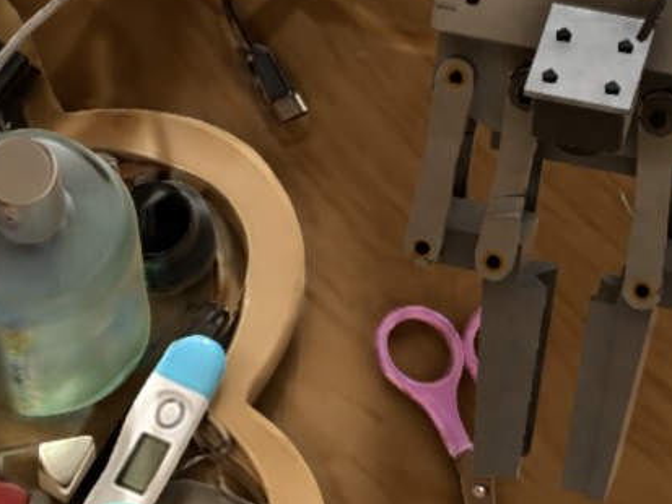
**Is distance camera to the white cable at pixel column 38, row 18 smaller than 0.64 metres? Return a boolean.**
False

**Checking: how far is the white cable at pixel column 38, row 18 from the spot at column 241, row 230? A rough figure will do.**
About 0.1 metres.

**I'd like the distance from the camera to the spot at column 2, row 252. A rough figure will do.**
About 1.2 metres.

**Assess if the spot at column 241, row 230 is at a larger distance from the camera than the spot at column 586, row 25. Return a boolean.**
True

**Find the depth of the spot at column 241, row 220. A rough figure will do.**
About 1.3 metres.

**How far back from the lens is the spot at column 228, row 236? A rough figure will do.**
About 1.3 metres.

**Let me check the distance from the spot at column 235, row 257 to the spot at column 7, row 369. A rough figure will do.**
About 0.1 metres.

